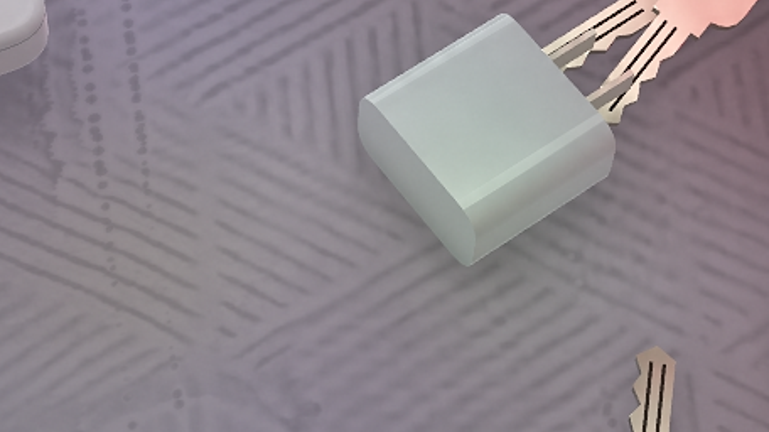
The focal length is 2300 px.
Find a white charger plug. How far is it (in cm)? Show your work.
Position in the image: (454, 122)
Opposite edges: (454, 42), (560, 205)
Size in the image = √((560 - 454)² + (205 - 42)²) = 194 px
Actual size ≈ 4.0 cm
Distance from the camera = focal length × actual size / size in the image = 2300 × 4.0 / 194 = 47.4 cm
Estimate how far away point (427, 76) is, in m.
0.473
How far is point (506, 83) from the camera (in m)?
0.473
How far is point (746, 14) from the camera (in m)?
0.505
